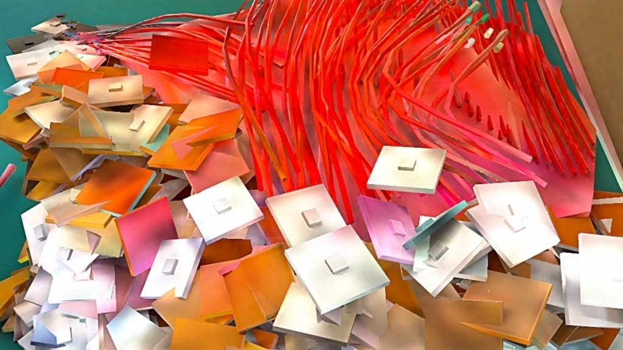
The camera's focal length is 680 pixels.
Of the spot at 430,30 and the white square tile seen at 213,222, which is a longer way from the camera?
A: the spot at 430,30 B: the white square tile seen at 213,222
A
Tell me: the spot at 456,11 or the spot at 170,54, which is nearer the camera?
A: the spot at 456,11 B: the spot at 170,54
B
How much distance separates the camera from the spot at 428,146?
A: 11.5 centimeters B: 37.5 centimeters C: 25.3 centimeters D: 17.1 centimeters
C
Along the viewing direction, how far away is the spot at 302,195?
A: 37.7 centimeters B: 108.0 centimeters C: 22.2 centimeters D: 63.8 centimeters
C
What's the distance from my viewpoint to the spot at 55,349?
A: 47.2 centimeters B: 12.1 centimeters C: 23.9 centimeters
C
